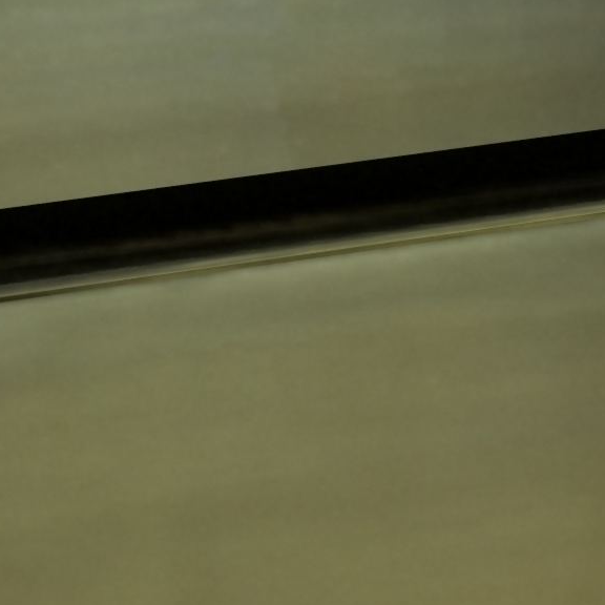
what depth is the surface at x=418, y=263 at
Report lengths in mm. Just the number.
455
From the camera, how far is the surface at x=262, y=298? Report lengths in mm. Just the number.
447
depth of the surface at x=158, y=255
Report lengths in mm. Just the number.
451
How much distance lies between the surface at x=418, y=263 and the surface at x=262, y=298, point to point? Report lengths in mm. Just the number.
40
